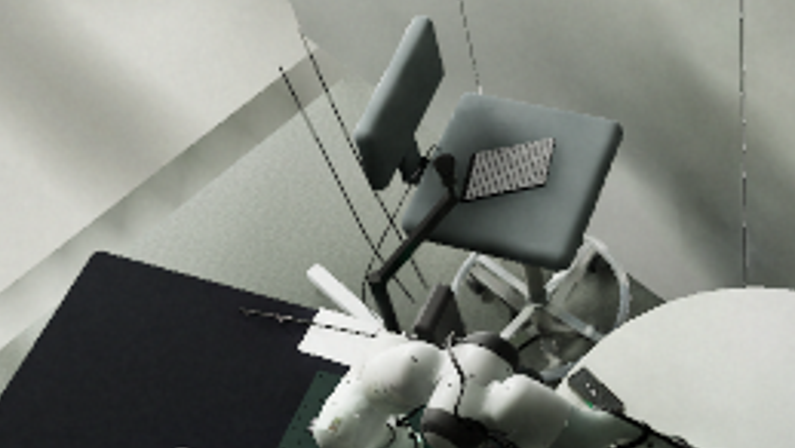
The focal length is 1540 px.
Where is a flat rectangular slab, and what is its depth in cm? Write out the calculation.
Location: (498, 176)
Edge pixels: (463, 179), (551, 161)
Size in pixels = sqrt((551 - 463)^2 + (179 - 161)^2) = 90 px
Real size: about 21.8 cm
Distance = focal length * real size / size in pixels = 1540 * 21.8 / 90 = 373.0 cm
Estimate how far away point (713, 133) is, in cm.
366.4
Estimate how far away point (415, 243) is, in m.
3.10
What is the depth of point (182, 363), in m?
3.34
